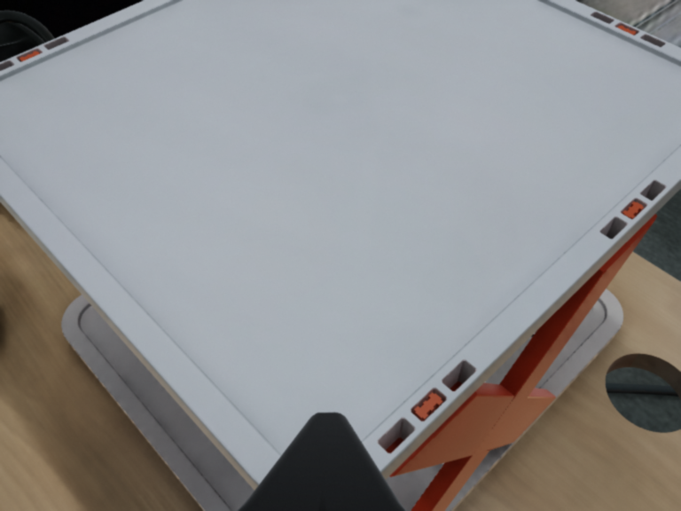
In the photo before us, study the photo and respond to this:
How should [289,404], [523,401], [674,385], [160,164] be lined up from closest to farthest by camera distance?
[289,404] → [160,164] → [523,401] → [674,385]

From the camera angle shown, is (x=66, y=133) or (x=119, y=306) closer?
(x=119, y=306)

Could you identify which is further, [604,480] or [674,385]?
[674,385]

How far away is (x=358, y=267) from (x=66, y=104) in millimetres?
146

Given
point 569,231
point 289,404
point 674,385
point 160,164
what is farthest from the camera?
point 674,385

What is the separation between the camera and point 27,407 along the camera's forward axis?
0.37 metres

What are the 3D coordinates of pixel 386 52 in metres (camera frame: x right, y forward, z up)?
(0.020, 0.293, 0.090)

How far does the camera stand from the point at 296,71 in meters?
0.28

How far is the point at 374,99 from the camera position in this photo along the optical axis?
27.2 centimetres

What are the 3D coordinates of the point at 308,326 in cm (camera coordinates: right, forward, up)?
(-1.0, 20.1, -2.2)

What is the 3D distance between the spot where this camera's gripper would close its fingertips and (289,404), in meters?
0.09

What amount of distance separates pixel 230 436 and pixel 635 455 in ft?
0.87

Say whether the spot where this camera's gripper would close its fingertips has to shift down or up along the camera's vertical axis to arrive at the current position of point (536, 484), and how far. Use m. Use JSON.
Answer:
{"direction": "down", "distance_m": 0.091}

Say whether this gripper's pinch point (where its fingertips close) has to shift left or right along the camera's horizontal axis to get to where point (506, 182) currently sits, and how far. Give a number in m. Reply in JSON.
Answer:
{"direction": "right", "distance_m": 0.063}

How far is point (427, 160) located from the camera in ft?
0.81

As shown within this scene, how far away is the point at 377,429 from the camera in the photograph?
177 millimetres

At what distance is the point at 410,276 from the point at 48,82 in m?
0.18

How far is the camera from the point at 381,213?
23.1cm

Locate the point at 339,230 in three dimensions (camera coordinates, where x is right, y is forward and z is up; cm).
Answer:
(0.0, 22.6, 0.9)

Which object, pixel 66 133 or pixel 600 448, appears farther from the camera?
pixel 600 448

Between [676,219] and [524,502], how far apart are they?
1.14 metres

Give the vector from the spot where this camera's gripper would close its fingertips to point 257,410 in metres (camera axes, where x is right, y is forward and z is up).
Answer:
(-0.021, 0.087, -0.015)

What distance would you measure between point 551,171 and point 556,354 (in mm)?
74

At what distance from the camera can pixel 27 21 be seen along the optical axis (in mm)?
509

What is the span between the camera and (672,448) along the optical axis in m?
0.36

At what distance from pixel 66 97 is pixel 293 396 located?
6.67 inches

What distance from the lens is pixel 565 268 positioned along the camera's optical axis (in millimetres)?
212
